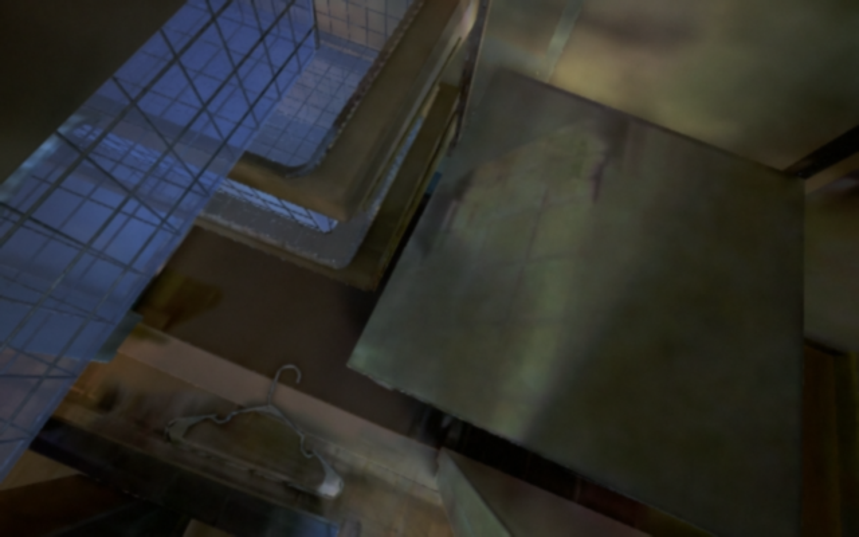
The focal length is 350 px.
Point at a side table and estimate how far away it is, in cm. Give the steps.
Pixel: (595, 356)
Edge pixels: (424, 211), (803, 376)
Span in the image = sqrt((803 - 424)^2 + (376 - 211)^2) = 413 px
Actual span: about 54.4 cm
Distance = focal length * actual span / span in the image = 350 * 54.4 / 413 = 46.1 cm
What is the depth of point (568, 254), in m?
0.491
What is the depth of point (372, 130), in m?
0.329
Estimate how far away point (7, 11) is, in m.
0.074
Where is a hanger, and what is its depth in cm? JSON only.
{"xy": [334, 489], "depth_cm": 80.0}
